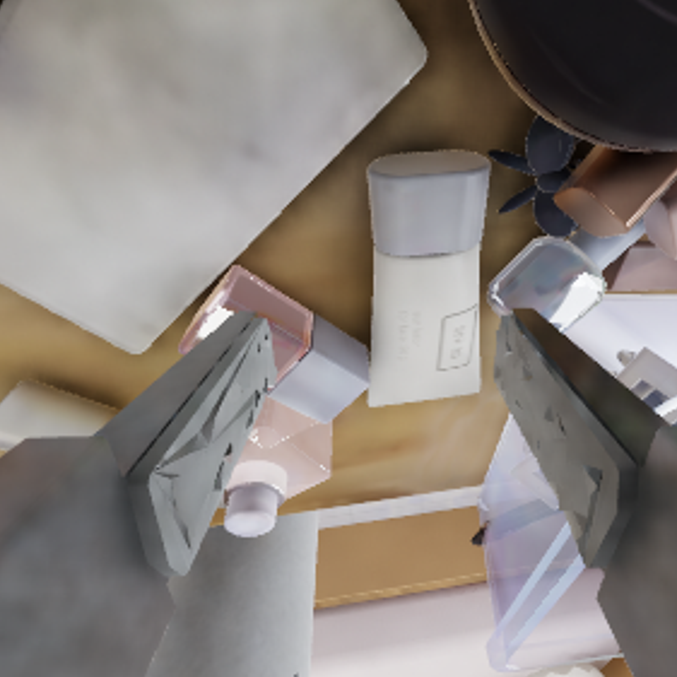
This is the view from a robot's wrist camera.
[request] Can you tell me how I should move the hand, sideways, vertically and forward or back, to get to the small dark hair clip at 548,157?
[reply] right: 47 mm, up: 34 mm and forward: 49 mm
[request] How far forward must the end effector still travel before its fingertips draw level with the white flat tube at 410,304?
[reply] about 51 mm
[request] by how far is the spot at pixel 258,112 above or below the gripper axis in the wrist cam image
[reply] up: 45 mm
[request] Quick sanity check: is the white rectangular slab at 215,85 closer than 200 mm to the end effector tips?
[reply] yep
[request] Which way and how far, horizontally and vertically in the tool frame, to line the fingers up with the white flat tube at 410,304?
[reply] right: 9 mm and down: 11 mm
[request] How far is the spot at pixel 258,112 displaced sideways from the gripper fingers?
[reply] left: 33 mm
